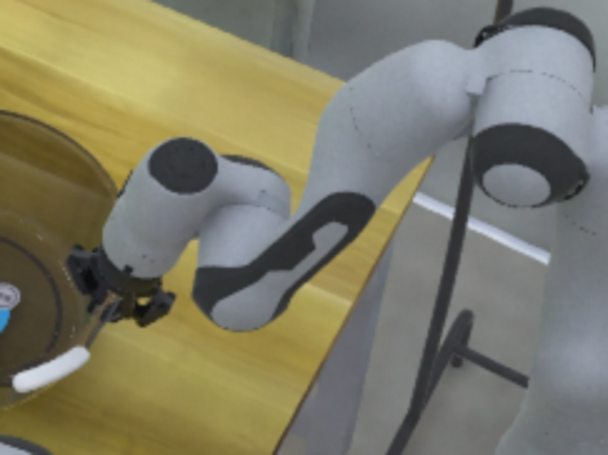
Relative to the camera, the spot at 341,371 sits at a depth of 17.1 feet.
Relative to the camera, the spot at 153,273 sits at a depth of 14.2 feet.
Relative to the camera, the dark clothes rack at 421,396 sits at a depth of 17.2 feet.
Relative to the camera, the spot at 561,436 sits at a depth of 14.5 feet.
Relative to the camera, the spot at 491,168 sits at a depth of 13.0 feet.
